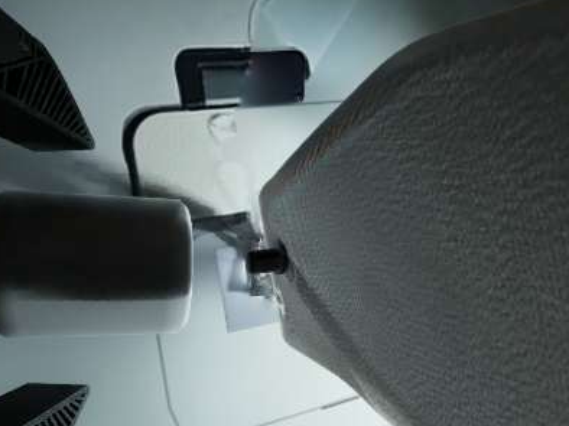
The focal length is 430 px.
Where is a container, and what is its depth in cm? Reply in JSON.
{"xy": [148, 273], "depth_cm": 15.9}
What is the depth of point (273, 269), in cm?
14.6
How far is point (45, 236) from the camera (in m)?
0.150
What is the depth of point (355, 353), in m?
0.113
